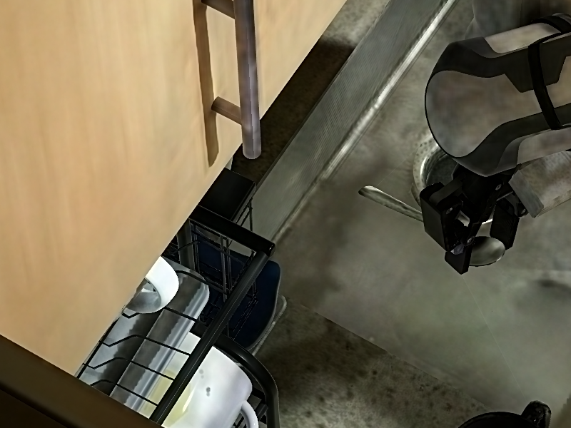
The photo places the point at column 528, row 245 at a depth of 3.04 metres.
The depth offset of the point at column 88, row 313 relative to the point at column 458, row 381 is -0.84 metres.
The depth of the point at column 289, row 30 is 2.21 metres.
